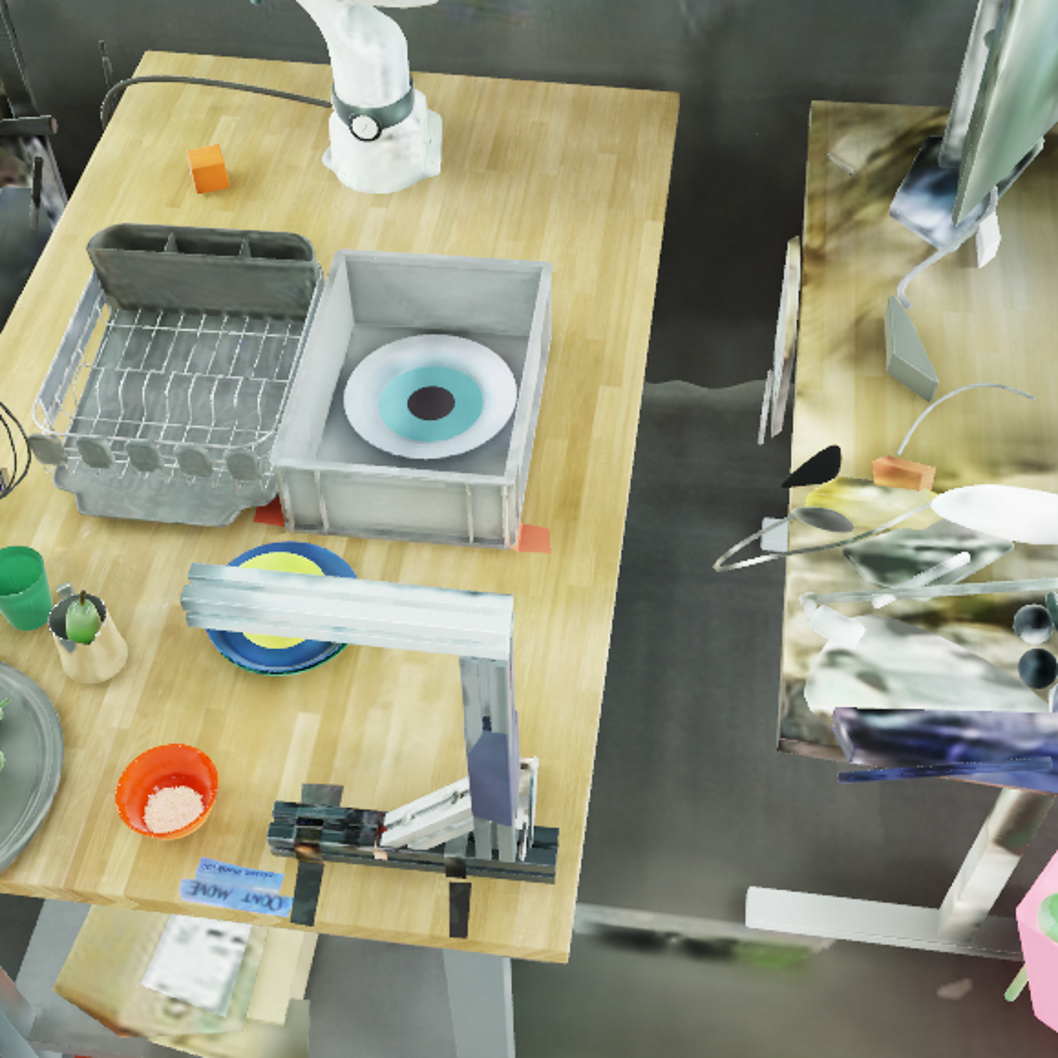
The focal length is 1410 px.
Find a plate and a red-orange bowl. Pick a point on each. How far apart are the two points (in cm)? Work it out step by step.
Plate: at (423, 413), depth: about 187.4 cm
Red-orange bowl: at (174, 764), depth: about 153.7 cm
Offset in the image plane: about 49.4 cm
Depth offset = 187.4 - 153.7 = 33.7 cm
Distance = sqrt(offset in the image plane^2 + depth offset^2) = sqrt(49.4^2 + 33.7^2) = 59.8 cm
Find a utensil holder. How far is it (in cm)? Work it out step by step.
Position in the image: (189, 284)
Opposite edges: (91, 263), (317, 278)
Apparent span = sqrt((317 - 91)^2 + (278 - 263)^2) = 226 px
Actual span: about 30.7 cm
Depth = focal length * actual span / apparent span = 1410 * 30.7 / 226 = 191.5 cm
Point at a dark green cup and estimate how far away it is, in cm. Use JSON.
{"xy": [11, 589], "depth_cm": 169.6}
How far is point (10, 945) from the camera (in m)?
2.251
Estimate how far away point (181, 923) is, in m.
1.959
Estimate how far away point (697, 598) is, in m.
2.626
